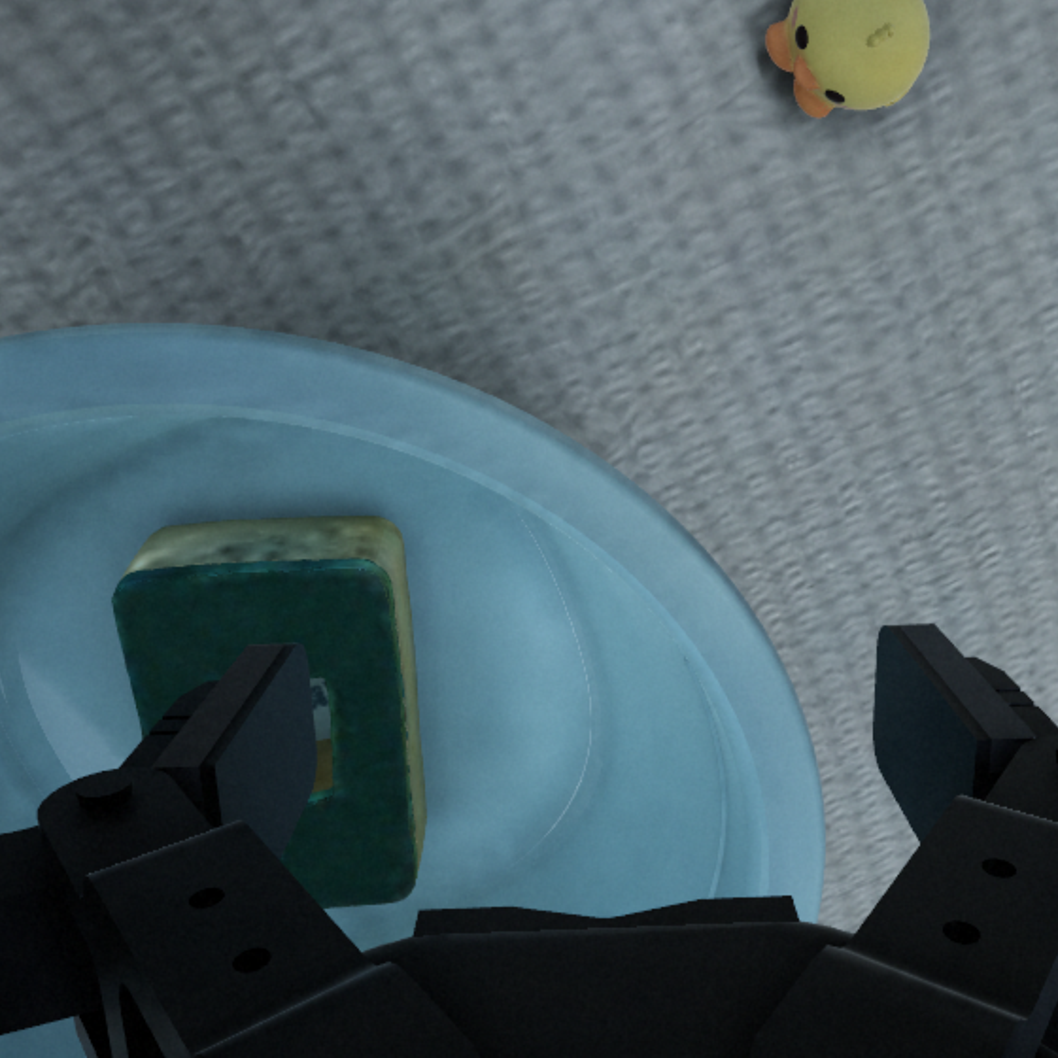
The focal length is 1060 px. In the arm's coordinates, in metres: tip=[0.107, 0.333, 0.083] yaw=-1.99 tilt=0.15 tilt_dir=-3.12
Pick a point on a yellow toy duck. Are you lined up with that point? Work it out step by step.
Yellow toy duck: pixel (845, 23)
Going straight down, the gripper lands at: (570, 533)
Error right in the image ~ 0.065 m
Error up in the image ~ 0.090 m
Image right, in the arm's axes = (cos(yaw), sin(yaw)) = (cos(-1.99), sin(-1.99)) = (-0.407, -0.913)
Image up, in the arm's axes = (-sin(yaw), cos(yaw)) = (0.913, -0.407)
Move = error right * image right + error up * image up = 0.065 * (-0.407, -0.913) + 0.090 * (0.913, -0.407) = (0.056, -0.096) m
New position = tip + move = (0.107, 0.333) + (0.056, -0.096) = (0.163, 0.237) m
Distance to move = sqrt(0.056**2 + (-0.096)**2) = 0.111 m
Lined up (within 0.02 m)? 0.111 >= 0.02, so no
